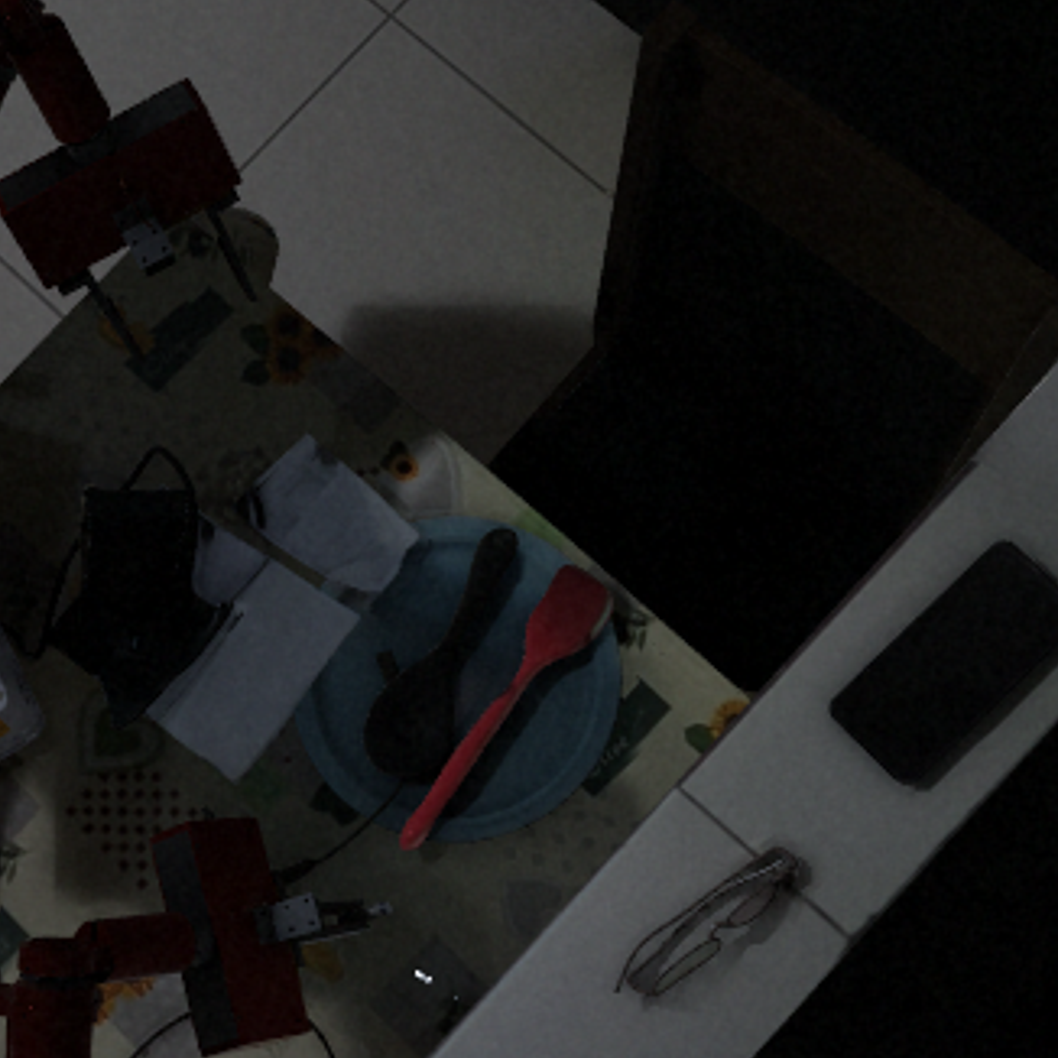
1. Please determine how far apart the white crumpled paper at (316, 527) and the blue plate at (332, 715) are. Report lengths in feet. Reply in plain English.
Straight-line distance, the white crumpled paper at (316, 527) to the blue plate at (332, 715): 0.5 ft.
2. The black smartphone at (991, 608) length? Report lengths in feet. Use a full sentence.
The longest side of the black smartphone at (991, 608) is approximately 0.6 ft.
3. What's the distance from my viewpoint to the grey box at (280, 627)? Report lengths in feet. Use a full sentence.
The scene depth at the grey box at (280, 627) is 5.4 ft.
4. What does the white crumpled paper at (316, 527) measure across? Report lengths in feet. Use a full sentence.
To grasp the white crumpled paper at (316, 527), the gripper must open about 0.3 ft.
